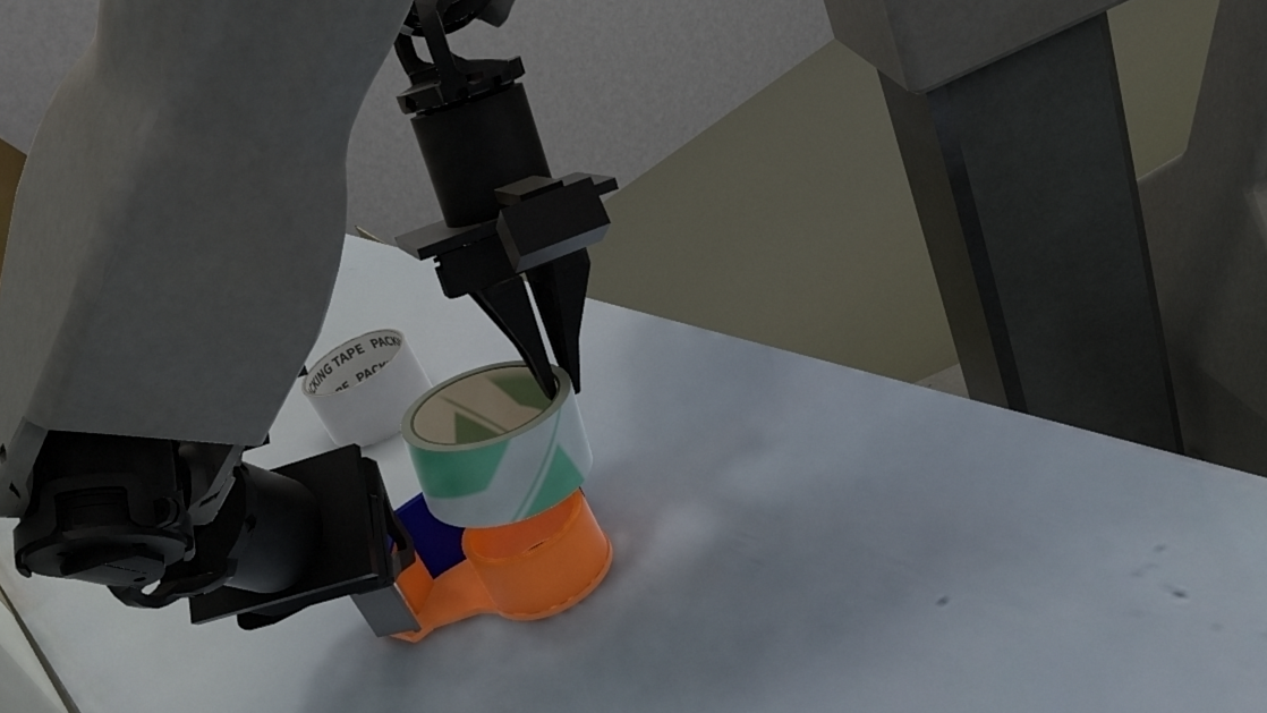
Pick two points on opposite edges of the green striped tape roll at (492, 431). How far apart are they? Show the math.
True size ~ 8.9 cm
Edges: (414, 472), (581, 416)
Apparent size = sqrt((581 - 414)**2 + (472 - 416)**2) = 176 px
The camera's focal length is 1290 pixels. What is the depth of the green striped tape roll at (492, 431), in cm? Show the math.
Distance = focal length * true size / apparent size = 1290 * 8.9 / 176 = 65.2 cm
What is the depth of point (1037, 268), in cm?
89.7
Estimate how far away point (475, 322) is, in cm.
101.2
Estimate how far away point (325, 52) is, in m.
0.416
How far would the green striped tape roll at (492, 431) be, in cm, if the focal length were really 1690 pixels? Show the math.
Distance = focal length * true size / apparent size = 1690 * 8.9 / 176 = 85.5 cm
